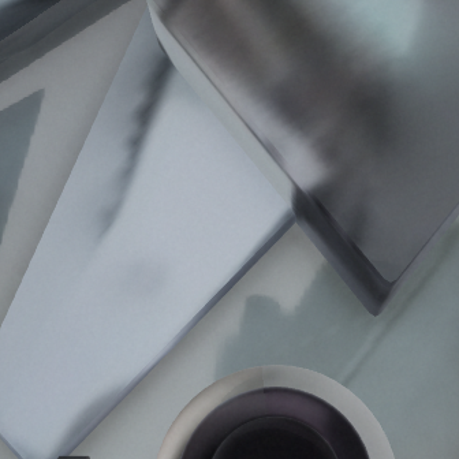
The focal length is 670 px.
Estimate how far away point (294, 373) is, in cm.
12.1
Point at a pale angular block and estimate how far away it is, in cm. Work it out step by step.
Pixel: (93, 282)
Opposite edges: (49, 221), (219, 299)
Size in pixels = sqrt((219 - 49)^2 + (299 - 221)^2) = 187 px
Actual size ≈ 6.8 cm
Distance = focal length * actual size / size in pixels = 670 * 6.8 / 187 = 24.4 cm
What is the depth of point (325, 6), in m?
0.236
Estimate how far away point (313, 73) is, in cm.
22.7
